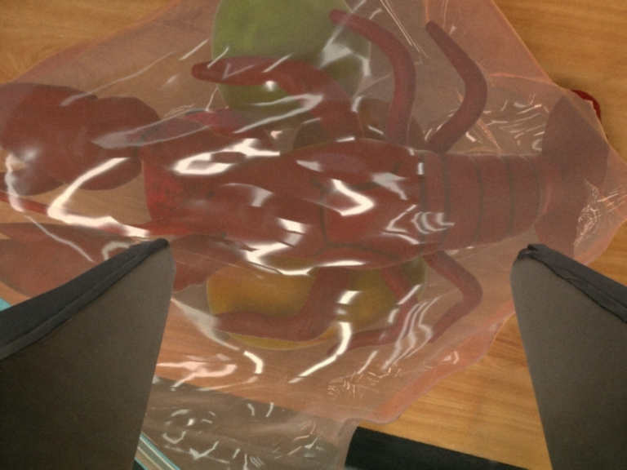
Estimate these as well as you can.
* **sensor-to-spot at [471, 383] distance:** 339 millimetres
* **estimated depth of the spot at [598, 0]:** 300 millimetres
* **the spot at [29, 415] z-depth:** 85 millimetres
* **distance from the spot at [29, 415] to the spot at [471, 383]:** 289 millimetres
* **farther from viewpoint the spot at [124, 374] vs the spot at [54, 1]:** The spot at [54, 1]
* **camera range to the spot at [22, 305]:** 101 millimetres
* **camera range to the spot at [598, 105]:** 282 millimetres
